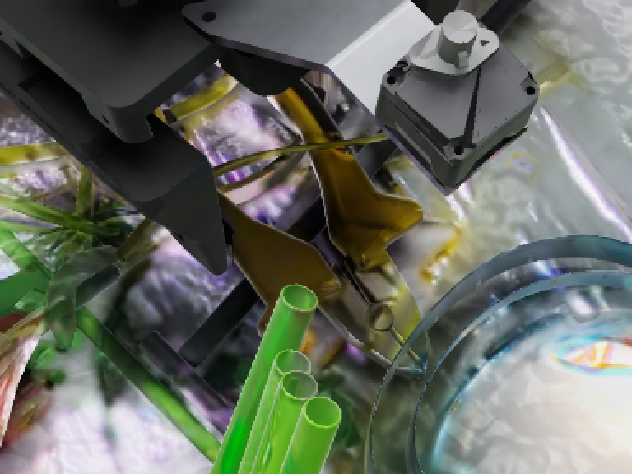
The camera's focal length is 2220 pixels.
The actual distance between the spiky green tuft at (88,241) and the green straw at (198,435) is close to 7 centimetres.
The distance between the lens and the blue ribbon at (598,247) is 63 centimetres.
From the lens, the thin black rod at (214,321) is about 63 centimetres away.
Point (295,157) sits 65 centimetres from the camera.
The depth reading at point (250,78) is 53 centimetres.
